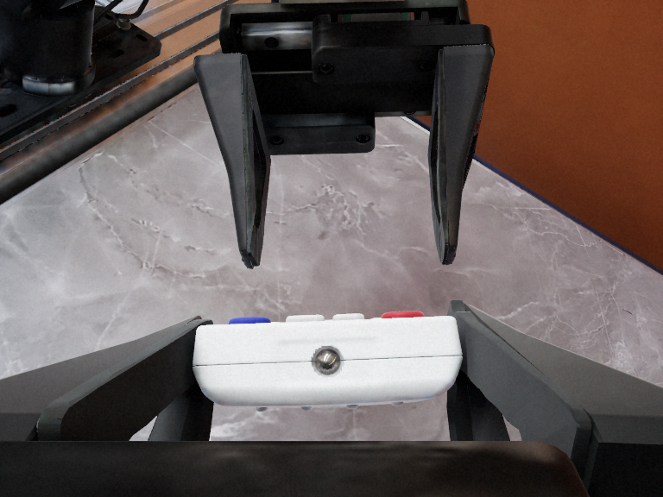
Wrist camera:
Which is closest to the camera between pixel (153, 297) and the white remote control located at (230, 352)? Answer in JSON. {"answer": "white remote control located at (230, 352)"}
When you look at this photo, can you tell me which of the two, pixel (36, 51) or pixel (556, 289), is positioned farther away from the camera that took it? Answer in JSON. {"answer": "pixel (556, 289)"}
Let me check the distance from the white remote control located at (230, 352) to pixel (556, 289). Use cm. Round it. Answer in JSON. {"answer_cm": 49}
From the camera's viewpoint, is pixel (113, 449) closer in than pixel (651, 358)? Answer in JSON. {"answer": true}
